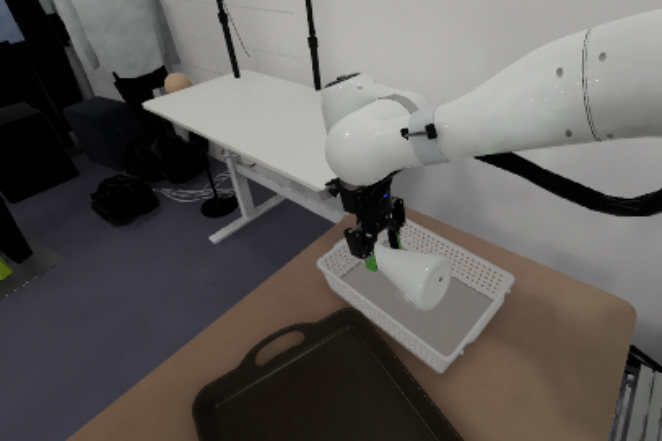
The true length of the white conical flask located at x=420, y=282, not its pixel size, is 120 millimetres.
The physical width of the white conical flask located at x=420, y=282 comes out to 81 millimetres.
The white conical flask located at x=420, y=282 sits 610 millimetres from the camera.
